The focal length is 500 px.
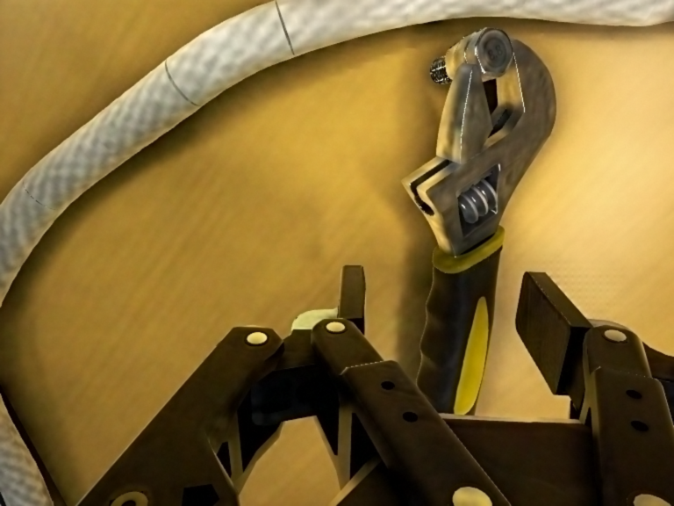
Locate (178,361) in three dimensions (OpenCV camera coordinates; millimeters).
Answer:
(-70, 48, 221)

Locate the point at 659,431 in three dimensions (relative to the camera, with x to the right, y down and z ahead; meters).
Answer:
(0.054, 0.030, 0.083)

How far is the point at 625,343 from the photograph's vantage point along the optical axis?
0.116 m

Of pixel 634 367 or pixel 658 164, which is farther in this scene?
pixel 658 164

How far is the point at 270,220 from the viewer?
192 mm

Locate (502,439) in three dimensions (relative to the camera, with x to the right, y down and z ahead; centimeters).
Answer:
(3.0, 3.4, 9.0)

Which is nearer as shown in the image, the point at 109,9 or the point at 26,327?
the point at 109,9

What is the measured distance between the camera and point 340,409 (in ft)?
0.341

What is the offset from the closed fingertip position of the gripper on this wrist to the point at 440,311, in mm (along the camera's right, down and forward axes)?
(2, 9, 7)

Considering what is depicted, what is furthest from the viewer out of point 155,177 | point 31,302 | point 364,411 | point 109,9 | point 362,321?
point 31,302

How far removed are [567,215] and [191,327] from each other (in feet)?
0.516

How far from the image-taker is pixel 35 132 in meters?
0.185

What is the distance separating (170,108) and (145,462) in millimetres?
110

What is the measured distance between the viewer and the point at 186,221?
0.639 ft

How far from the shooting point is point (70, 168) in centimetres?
17.1

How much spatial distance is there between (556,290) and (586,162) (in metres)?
0.057

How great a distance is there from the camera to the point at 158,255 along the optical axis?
20.1 cm

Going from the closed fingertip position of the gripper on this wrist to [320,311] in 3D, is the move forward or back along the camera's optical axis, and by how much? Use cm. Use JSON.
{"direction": "back", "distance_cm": 3.1}

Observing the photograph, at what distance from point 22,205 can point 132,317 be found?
63 mm

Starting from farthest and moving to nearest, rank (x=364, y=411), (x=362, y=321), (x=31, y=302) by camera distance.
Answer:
(x=31, y=302) > (x=362, y=321) > (x=364, y=411)

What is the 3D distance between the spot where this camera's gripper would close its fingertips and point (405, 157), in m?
0.049

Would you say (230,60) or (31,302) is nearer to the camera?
(230,60)

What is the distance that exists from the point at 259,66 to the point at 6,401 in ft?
0.660

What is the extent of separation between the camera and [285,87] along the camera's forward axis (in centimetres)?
17.3

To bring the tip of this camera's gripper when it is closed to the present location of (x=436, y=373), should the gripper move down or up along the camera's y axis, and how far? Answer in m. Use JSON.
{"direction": "down", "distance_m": 0.033}

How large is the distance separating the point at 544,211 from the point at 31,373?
0.233 metres

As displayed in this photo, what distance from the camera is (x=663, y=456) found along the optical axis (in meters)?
0.078
